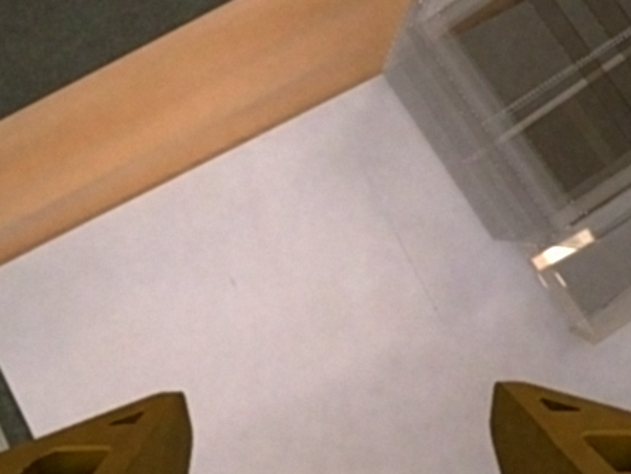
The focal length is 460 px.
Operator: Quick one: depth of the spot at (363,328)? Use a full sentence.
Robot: The distance from the camera to the spot at (363,328) is 12 inches.
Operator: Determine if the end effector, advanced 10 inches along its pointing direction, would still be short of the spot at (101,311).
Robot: Nope
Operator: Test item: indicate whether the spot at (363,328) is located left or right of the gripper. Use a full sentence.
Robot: Relative to the end effector, the spot at (363,328) falls on the right.
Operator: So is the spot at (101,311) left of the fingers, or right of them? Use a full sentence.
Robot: To line up with the spot at (101,311), the gripper must shift left.
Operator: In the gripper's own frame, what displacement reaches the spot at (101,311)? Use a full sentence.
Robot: In the gripper frame, the offset from the fingertips to the spot at (101,311) is 6 inches to the left, 5 inches down and 7 inches forward.
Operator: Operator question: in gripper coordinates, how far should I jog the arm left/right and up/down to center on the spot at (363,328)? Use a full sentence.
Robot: The in-plane displacement from the gripper axis to the spot at (363,328) amounts to 1 inch to the right and 5 inches down.
